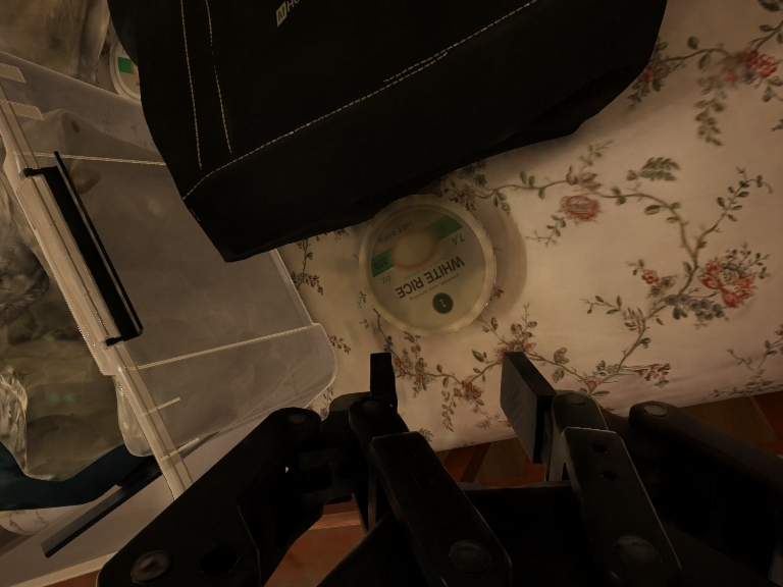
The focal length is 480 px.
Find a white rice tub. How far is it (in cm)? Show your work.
Pixel: (431, 261)
Edges: (427, 193), (427, 336)
Size in pixels = 336 − 193 = 143 px
Physical size ≈ 12.5 cm
Depth = focal length × physical size / size in pixels = 480 × 12.5 / 143 = 42.0 cm
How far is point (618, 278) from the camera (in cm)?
37.7
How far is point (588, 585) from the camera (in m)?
0.073
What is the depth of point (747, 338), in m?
0.354
